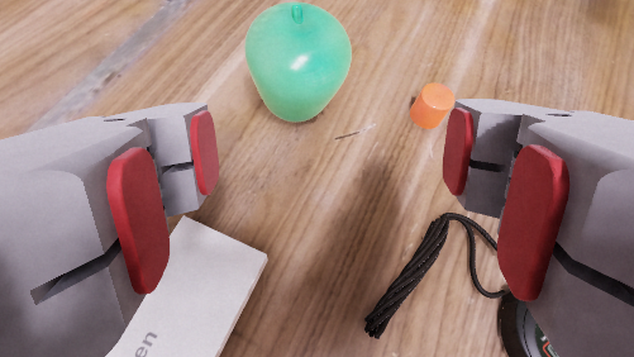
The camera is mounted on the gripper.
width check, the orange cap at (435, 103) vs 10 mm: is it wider Yes.
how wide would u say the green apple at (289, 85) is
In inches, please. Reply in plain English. The breadth of the green apple at (289, 85) is about 2.7 in.
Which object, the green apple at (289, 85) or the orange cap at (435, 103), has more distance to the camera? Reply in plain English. Comparing the green apple at (289, 85) with the orange cap at (435, 103), the object at greater depth is the orange cap.
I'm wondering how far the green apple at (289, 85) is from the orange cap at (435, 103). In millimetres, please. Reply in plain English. The Euclidean distance from the orange cap at (435, 103) to the green apple at (289, 85) measures 118 mm.
